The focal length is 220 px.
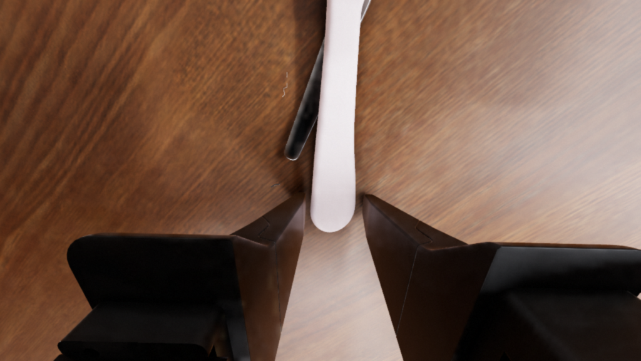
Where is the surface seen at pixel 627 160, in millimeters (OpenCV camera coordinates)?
(142, -9, 103)

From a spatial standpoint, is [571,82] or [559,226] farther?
[559,226]

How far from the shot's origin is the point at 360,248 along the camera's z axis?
0.124m

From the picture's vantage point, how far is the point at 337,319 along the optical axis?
0.485 feet

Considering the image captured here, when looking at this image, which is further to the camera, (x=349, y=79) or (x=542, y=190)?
(x=542, y=190)

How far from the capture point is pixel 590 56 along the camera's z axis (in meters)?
0.087

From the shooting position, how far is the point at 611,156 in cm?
10.2

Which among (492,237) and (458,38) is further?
(492,237)

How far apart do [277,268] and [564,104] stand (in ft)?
0.432

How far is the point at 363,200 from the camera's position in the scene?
11.0 centimetres

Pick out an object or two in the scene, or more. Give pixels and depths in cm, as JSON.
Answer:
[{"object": "pale pink knife", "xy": [327, 217], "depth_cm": 10.6}]

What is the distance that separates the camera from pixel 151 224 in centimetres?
11.9

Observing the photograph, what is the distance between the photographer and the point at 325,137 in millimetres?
90

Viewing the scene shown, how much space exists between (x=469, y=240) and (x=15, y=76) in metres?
0.222

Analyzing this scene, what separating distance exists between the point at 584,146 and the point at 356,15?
0.386ft

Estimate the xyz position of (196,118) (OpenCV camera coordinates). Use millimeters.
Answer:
(-54, -27, 98)

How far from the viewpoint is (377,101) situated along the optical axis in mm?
94
